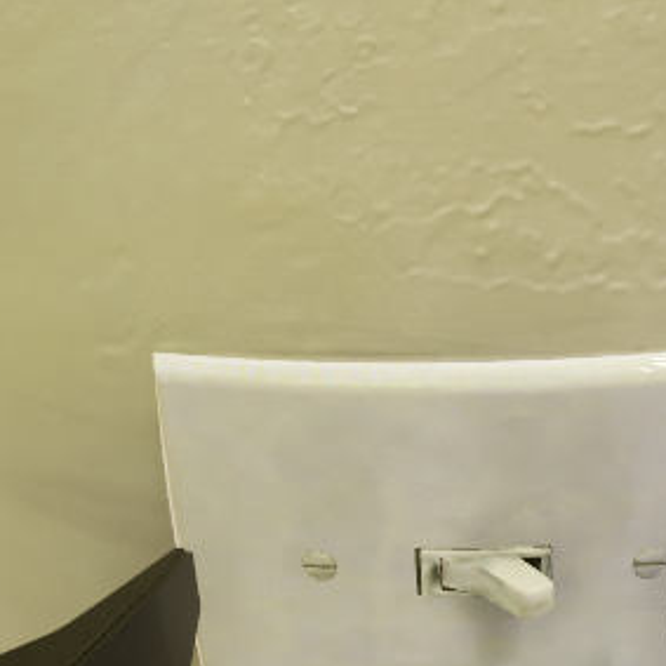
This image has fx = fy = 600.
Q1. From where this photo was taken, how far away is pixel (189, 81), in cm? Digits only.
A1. 10.8

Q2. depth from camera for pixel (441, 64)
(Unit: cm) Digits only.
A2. 9.4

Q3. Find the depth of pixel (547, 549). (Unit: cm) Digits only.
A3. 10.0

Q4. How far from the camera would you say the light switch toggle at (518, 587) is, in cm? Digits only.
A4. 9.1

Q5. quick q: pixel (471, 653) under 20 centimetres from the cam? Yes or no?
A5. Yes.

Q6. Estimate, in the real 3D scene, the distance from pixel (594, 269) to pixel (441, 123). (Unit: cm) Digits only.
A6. 3.6

